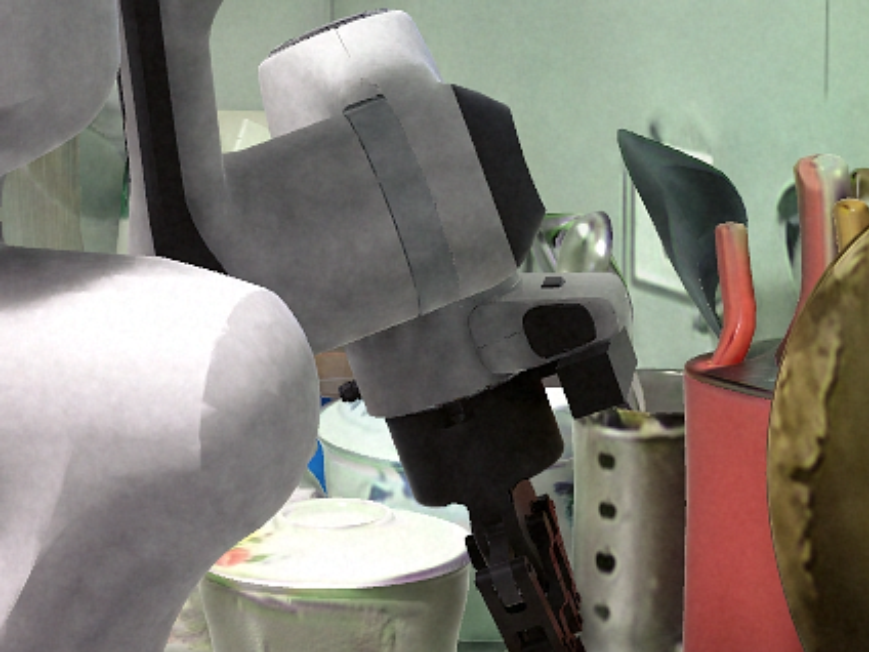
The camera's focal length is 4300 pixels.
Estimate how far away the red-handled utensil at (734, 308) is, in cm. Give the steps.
True size ≈ 7.6 cm
Edge pixels: (733, 364), (737, 223)
Apparent size = sqrt((737 - 733)^2 + (364 - 223)^2) = 141 px
Depth = focal length * true size / apparent size = 4300 * 7.6 / 141 = 231.8 cm
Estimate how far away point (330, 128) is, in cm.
187.6
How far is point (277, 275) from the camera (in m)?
1.847
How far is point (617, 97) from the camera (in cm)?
261.6
